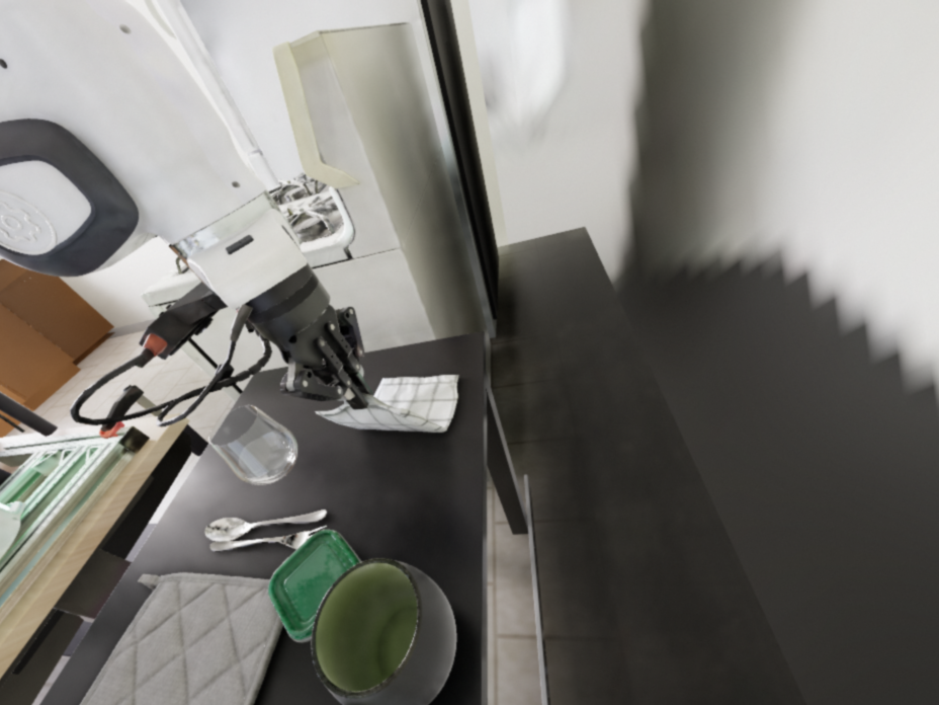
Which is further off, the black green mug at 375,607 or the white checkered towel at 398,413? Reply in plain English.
Of the black green mug at 375,607 and the white checkered towel at 398,413, the one farther from the camera is the white checkered towel.
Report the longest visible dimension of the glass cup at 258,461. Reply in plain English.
Tip to tip, the glass cup at 258,461 measures about 11.8 cm.
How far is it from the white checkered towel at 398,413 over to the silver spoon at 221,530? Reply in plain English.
Going straight from the white checkered towel at 398,413 to the silver spoon at 221,530 covers 30.7 cm.
